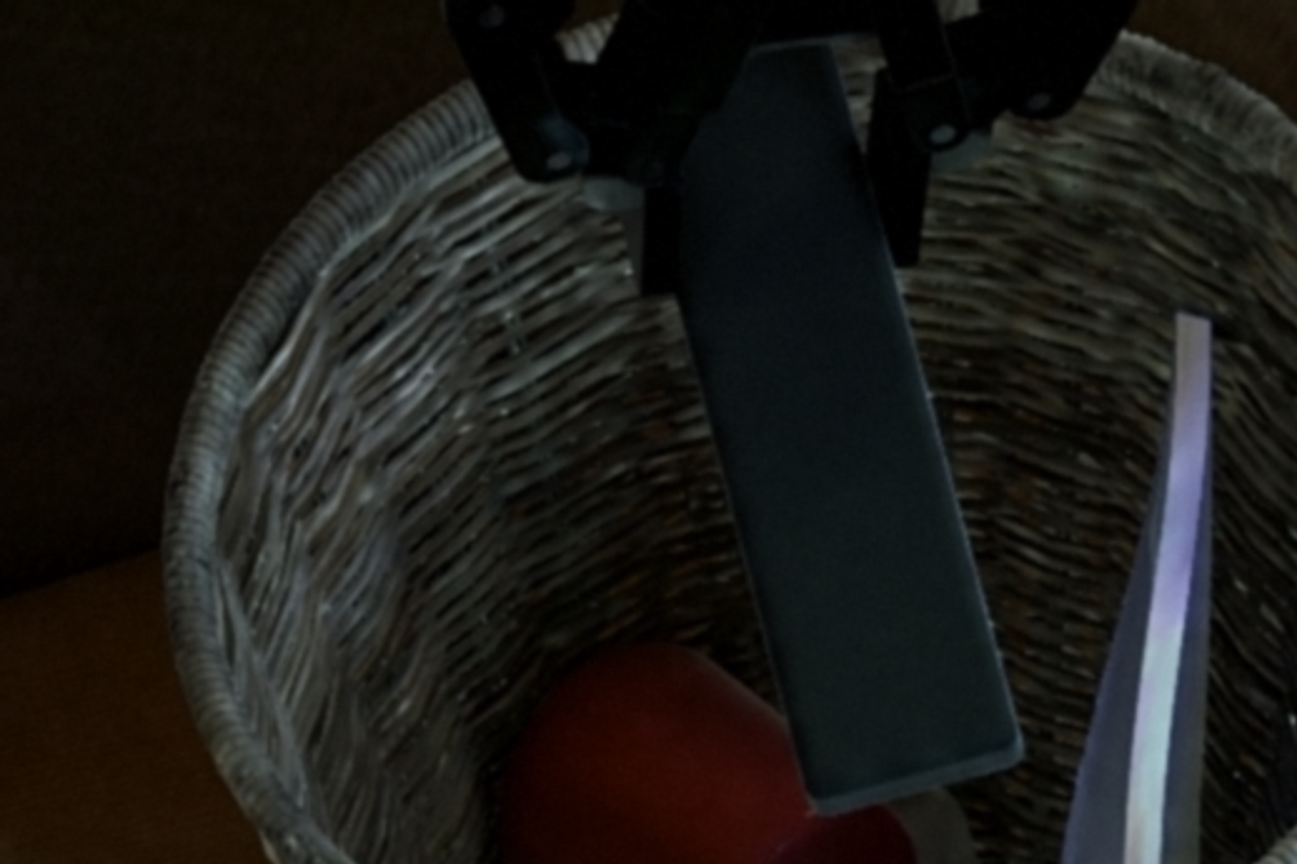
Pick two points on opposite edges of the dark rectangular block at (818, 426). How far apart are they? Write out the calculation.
Physical span: about 4.2 cm
Edges: (716, 454), (928, 397)
Span in the image = sqrt((928 - 716)^2 + (454 - 397)^2) = 220 px
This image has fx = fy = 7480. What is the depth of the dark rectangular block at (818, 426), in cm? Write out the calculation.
Depth = focal length * physical span / span in the image = 7480 * 4.2 / 220 = 142.8 cm
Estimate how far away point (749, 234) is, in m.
1.439
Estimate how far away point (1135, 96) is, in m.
1.622
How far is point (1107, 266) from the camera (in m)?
1.661
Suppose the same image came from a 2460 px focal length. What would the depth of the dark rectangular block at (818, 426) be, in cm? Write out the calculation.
Depth = focal length * physical span / span in the image = 2460 * 4.2 / 220 = 47.0 cm
